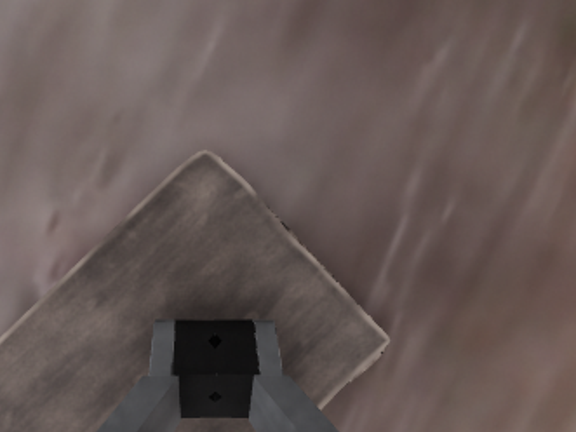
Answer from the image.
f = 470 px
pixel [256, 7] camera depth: 130 mm
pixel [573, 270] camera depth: 149 mm
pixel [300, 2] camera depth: 132 mm
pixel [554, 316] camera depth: 149 mm
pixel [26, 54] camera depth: 120 mm
